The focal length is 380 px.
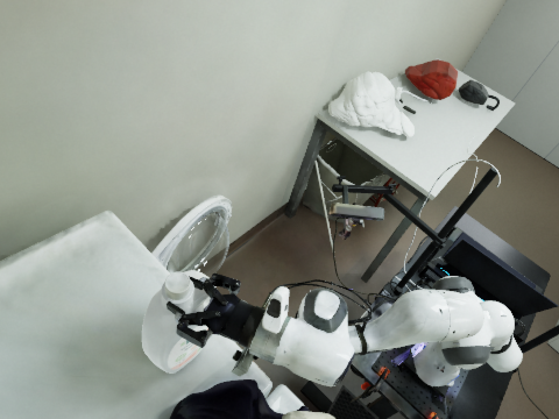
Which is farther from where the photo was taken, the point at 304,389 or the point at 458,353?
the point at 304,389

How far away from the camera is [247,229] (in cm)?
248.2

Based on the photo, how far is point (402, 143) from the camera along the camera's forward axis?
2131mm

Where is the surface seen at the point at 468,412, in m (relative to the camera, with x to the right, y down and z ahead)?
(0.698, 0.749, 1.359)

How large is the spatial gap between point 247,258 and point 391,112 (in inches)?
50.30

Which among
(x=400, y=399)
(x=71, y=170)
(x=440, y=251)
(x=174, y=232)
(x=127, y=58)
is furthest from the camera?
(x=440, y=251)

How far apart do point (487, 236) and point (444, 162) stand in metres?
0.47

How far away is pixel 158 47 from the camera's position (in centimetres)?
106.3

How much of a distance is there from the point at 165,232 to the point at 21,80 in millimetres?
941

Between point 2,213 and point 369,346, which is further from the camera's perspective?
point 2,213

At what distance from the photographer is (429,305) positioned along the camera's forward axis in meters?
0.76

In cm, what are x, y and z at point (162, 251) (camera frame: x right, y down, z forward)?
(-46.3, 16.9, 154.2)

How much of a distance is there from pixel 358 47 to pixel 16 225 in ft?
5.68

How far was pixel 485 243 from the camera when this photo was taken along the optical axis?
196.9 cm

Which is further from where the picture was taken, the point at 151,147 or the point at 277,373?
the point at 277,373

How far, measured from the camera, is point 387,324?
80.9 cm

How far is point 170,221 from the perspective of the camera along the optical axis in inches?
66.45

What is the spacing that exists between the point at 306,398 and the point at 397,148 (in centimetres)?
144.5

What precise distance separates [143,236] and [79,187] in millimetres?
467

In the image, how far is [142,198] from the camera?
56.44 inches

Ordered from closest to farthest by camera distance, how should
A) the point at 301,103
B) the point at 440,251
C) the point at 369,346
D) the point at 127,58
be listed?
the point at 369,346
the point at 127,58
the point at 440,251
the point at 301,103

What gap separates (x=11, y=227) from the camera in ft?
3.53

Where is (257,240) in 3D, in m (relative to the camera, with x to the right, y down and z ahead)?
(-0.144, 0.212, 2.623)
